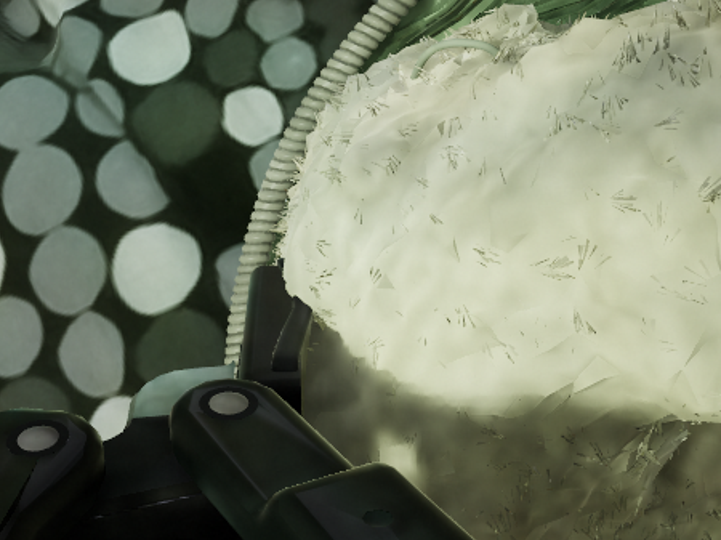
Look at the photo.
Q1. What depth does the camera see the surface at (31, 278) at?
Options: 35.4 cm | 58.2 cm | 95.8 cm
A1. 58.2 cm

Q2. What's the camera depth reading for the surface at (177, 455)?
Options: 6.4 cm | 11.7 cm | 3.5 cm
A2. 11.7 cm

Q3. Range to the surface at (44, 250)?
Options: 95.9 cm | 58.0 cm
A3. 58.0 cm

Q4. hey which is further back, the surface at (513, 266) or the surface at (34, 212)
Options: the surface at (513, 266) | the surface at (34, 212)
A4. the surface at (34, 212)

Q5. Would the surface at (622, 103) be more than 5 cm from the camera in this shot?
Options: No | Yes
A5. Yes

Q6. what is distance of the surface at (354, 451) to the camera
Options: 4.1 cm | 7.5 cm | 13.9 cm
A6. 13.9 cm

